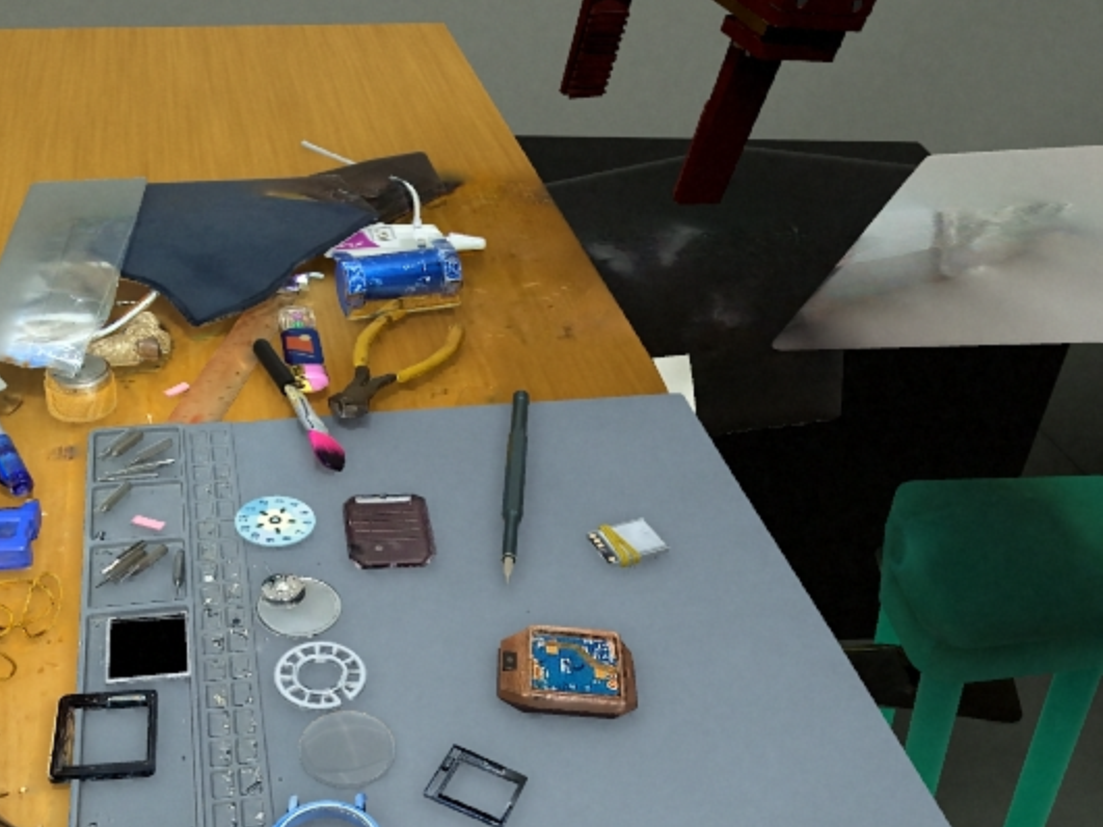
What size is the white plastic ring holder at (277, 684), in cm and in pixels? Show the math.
Physical size ≈ 3.6 cm
Edge pixels: (274, 676), (365, 676)
Size in pixels = 365 − 274 = 91 px
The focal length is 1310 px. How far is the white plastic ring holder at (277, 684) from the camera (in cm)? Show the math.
Depth = focal length × physical size / size in pixels = 1310 × 3.6 / 91 = 51.8 cm
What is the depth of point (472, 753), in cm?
49.5
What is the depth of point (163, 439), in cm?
65.7
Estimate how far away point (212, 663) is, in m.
0.531
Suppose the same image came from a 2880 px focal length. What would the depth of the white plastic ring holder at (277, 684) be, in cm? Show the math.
Depth = focal length × physical size / size in pixels = 2880 × 3.6 / 91 = 113.9 cm
